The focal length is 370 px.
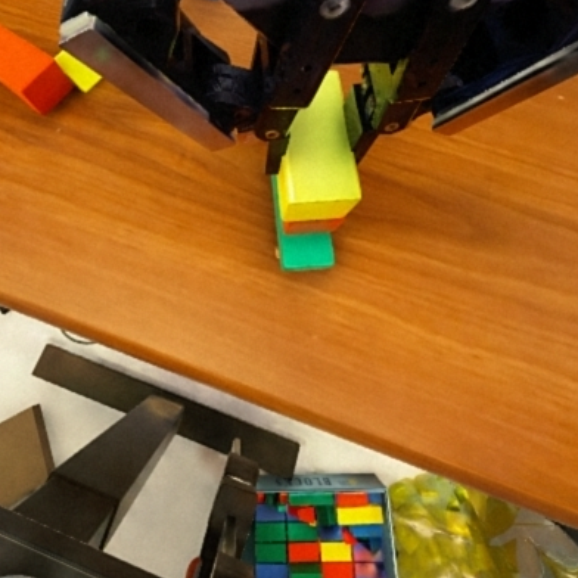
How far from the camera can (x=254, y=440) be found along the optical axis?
35.39 inches

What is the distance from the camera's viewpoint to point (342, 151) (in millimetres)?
139

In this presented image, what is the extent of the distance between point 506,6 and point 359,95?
4.9 cm

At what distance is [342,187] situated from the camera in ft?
0.452

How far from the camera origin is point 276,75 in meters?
0.079

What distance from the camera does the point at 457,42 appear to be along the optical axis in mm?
72

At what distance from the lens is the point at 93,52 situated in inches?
2.35

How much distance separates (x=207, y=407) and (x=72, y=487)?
468mm

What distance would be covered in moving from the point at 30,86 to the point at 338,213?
0.199 metres

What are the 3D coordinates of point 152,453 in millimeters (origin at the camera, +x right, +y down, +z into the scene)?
(-197, 198, 581)

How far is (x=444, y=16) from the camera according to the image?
6.4 centimetres

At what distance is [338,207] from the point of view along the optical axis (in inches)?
5.79

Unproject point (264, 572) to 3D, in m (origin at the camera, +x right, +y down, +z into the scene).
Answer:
(-0.065, 0.494, 0.911)

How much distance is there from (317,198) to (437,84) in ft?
0.192
